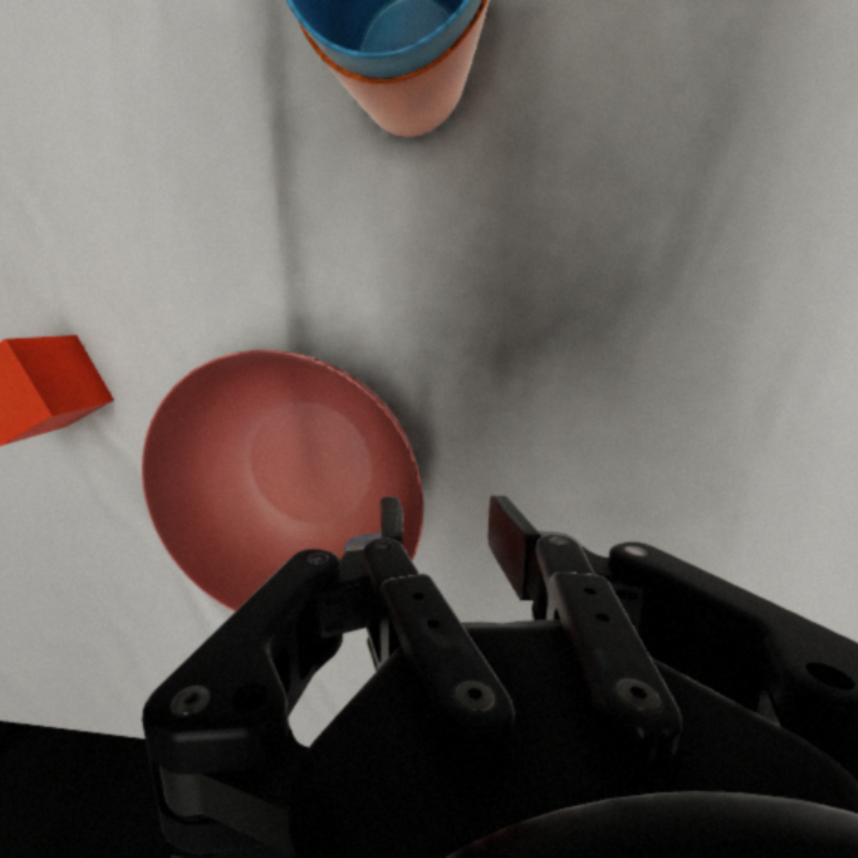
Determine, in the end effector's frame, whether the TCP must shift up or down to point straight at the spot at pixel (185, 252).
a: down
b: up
b
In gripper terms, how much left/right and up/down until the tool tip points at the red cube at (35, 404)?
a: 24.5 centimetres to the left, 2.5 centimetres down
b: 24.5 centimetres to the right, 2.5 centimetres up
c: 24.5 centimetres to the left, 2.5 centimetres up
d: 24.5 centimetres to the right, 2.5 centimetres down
c
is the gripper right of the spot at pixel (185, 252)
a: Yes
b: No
a
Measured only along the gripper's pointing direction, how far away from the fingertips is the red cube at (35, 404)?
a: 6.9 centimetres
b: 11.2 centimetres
b
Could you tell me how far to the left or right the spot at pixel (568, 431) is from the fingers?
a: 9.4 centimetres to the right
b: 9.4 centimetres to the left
a
